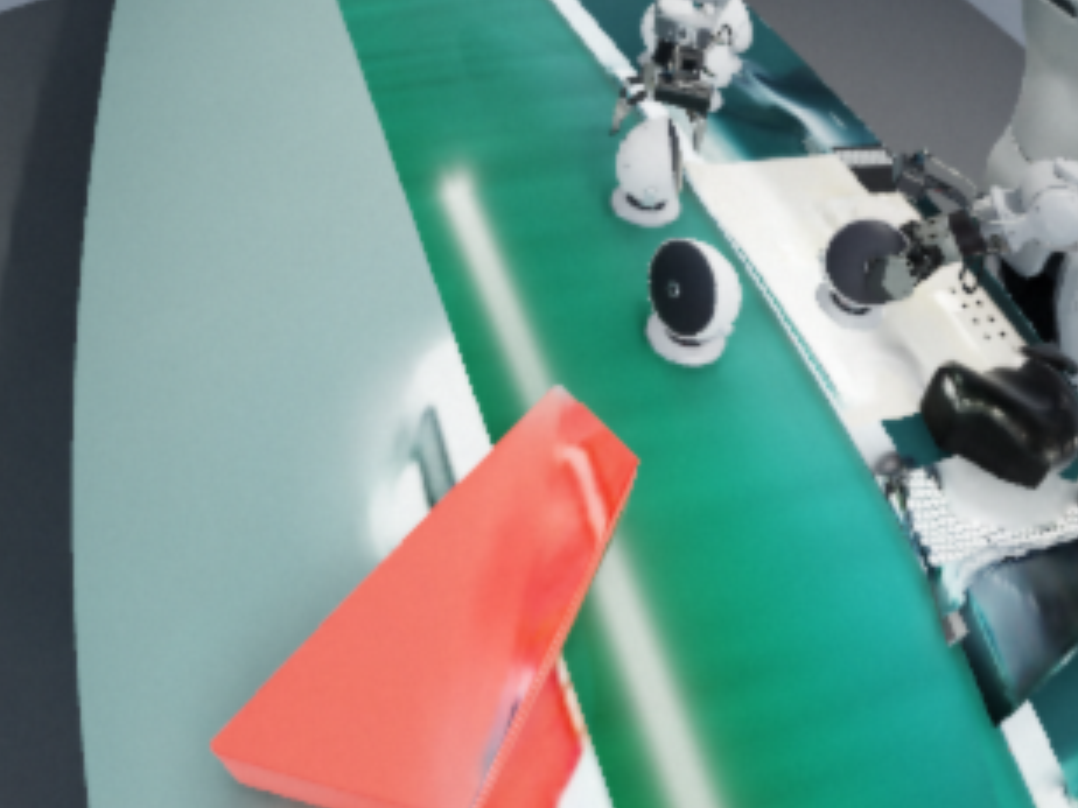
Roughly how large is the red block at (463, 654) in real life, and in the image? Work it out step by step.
Actual size ≈ 40.9 cm
Edges: (322, 805), (636, 472)
Size in pixels = sqrt((636 - 322)^2 + (805 - 472)^2) = 458 px
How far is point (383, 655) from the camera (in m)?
0.727
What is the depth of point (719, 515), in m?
0.913
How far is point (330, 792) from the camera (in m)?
0.688
